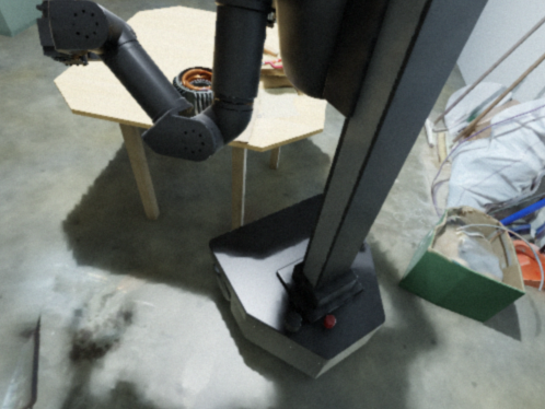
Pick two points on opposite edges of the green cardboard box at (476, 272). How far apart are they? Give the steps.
True size ≈ 46.0 cm
Opposite edges: (456, 312), (502, 224)
Size in the image = sqrt((502 - 456)^2 + (312 - 224)^2) = 99 px
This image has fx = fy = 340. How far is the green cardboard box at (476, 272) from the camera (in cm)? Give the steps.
Distance = focal length * true size / size in the image = 340 * 46.0 / 99 = 158.0 cm
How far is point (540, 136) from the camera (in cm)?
161.6
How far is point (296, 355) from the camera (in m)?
1.198
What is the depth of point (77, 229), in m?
1.613
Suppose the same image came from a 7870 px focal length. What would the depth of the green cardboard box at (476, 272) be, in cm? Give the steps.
Distance = focal length * true size / size in the image = 7870 * 46.0 / 99 = 3656.8 cm
